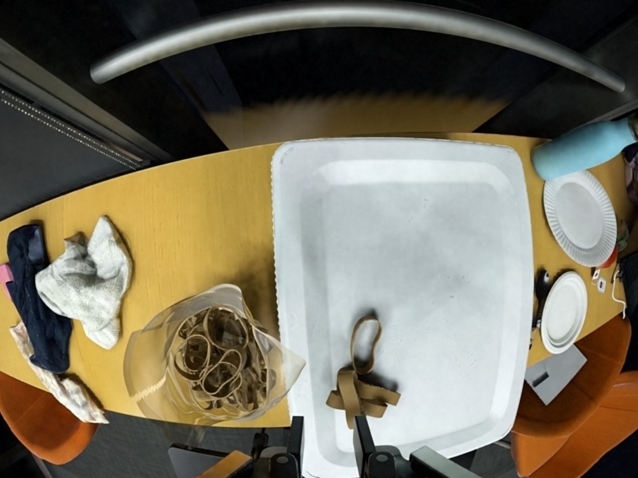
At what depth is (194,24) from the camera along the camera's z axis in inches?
8.38

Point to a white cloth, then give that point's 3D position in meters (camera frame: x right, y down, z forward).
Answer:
(84, 277), at (-0.394, 0.064, 0.336)

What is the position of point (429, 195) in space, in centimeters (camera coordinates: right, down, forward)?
(10.2, -4.0, 23.5)

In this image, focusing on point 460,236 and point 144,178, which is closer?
point 460,236

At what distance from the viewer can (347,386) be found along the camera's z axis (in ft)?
0.631

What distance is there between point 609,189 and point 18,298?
56.42 inches

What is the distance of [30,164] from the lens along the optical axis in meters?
0.282

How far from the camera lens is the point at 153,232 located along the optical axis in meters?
0.382

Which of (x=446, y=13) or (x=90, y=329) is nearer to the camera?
(x=446, y=13)

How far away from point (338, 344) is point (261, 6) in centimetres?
35.7

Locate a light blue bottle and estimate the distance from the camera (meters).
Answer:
(579,152), 0.274 meters

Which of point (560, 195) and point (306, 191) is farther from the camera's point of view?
point (560, 195)

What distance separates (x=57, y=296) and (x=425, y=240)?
1.886 feet

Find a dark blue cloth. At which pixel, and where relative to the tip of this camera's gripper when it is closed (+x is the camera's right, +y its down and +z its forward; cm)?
(50, 325), offset (-55.0, 6.3, 20.3)

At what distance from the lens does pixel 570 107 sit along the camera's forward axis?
423 millimetres

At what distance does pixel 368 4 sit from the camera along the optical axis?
0.715 ft

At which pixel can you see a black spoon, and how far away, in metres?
[542,280], 0.388 metres

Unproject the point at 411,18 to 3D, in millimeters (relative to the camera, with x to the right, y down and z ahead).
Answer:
(107, -254, 228)

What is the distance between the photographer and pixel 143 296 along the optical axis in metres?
0.378

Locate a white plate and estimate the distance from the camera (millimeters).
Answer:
(571, 298), 392 millimeters

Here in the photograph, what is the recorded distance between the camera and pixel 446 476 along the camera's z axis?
0.069 metres

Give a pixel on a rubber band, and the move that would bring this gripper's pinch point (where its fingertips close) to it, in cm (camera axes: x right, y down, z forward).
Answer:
[352, 407], offset (2.1, 2.4, 5.6)

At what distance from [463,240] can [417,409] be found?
177 millimetres
